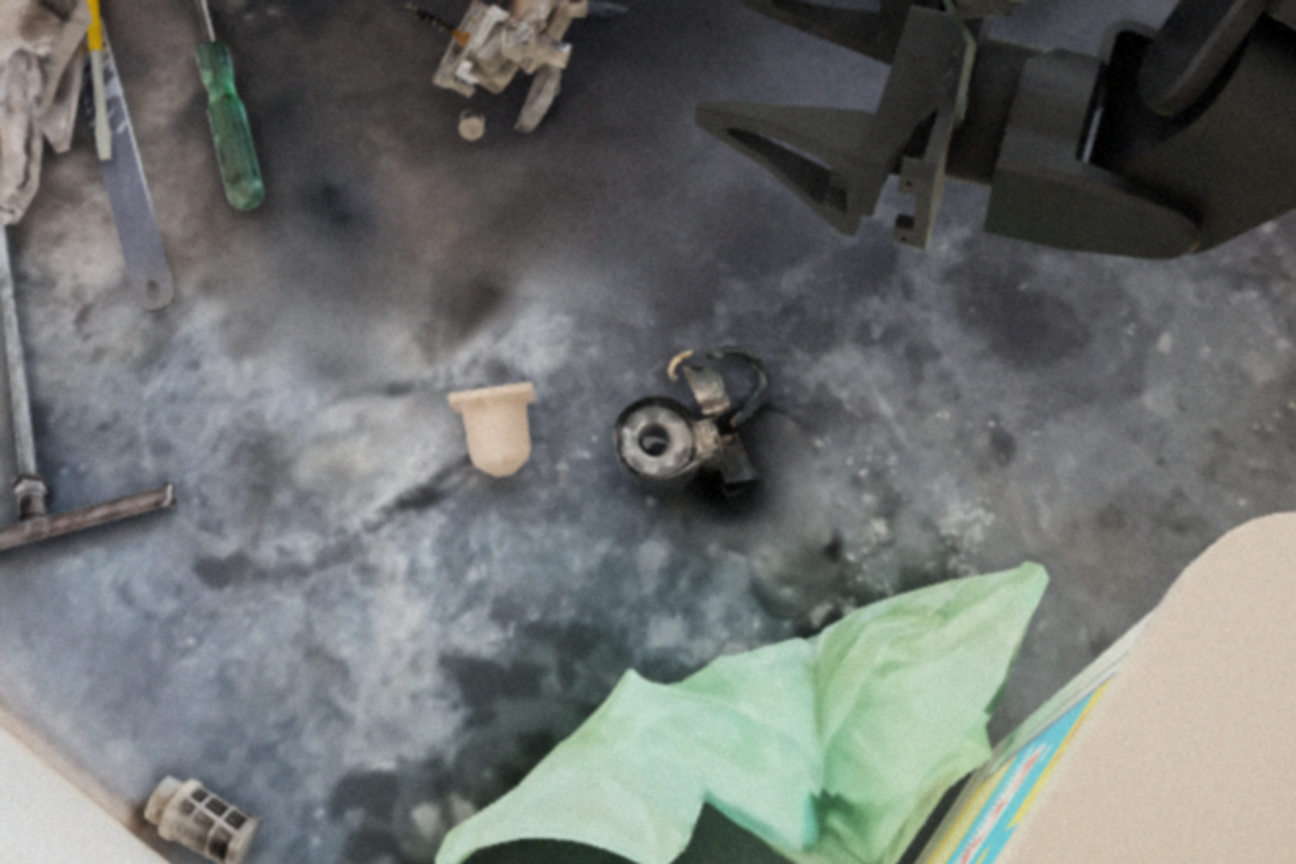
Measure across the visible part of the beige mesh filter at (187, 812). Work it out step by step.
Real size: about 5.3 cm
Edges: (152, 795), (253, 845)
Size in pixels = sqrt((253 - 152)^2 + (845 - 795)^2) = 113 px
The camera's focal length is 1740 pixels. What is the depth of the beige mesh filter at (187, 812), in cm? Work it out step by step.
Depth = focal length * real size / size in pixels = 1740 * 5.3 / 113 = 81.6 cm
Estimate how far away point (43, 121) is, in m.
0.933
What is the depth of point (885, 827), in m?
0.768
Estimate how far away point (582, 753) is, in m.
0.731
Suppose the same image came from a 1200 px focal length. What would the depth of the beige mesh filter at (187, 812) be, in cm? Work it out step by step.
Depth = focal length * real size / size in pixels = 1200 * 5.3 / 113 = 56.3 cm
